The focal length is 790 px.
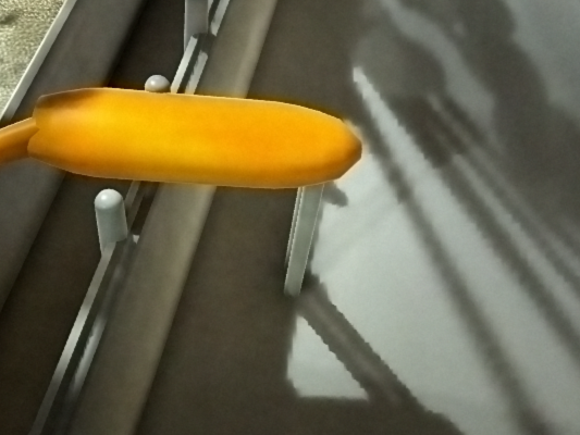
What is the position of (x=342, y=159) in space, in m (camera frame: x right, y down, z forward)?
(0.014, -0.016, 0.216)

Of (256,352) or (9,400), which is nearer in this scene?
(9,400)

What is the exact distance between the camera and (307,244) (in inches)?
10.06

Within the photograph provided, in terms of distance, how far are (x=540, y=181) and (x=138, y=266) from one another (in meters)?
0.186

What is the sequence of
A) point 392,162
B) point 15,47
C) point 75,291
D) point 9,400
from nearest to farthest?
point 9,400 → point 75,291 → point 392,162 → point 15,47

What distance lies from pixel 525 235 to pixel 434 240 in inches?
1.49

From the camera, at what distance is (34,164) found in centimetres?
25.4

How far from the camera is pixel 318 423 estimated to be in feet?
0.869

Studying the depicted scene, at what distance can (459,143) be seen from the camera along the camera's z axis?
336 mm

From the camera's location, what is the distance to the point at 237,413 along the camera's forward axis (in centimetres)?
26.4

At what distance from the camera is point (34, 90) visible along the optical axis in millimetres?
243

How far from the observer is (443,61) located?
0.361 metres

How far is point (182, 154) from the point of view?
21.0cm

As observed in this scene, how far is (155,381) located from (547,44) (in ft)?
0.801

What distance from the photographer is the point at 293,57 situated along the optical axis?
35.3cm

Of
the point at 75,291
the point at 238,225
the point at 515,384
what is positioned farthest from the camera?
the point at 238,225

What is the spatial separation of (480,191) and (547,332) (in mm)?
64

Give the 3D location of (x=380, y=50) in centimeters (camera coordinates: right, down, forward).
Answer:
(4.2, -7.7, 36.1)

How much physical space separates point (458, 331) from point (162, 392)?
0.354 ft

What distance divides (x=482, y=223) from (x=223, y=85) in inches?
4.61

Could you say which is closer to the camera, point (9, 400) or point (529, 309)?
point (9, 400)

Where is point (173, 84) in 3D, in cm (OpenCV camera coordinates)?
(-3.6, -4.1, 24.4)

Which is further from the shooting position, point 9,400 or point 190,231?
point 190,231
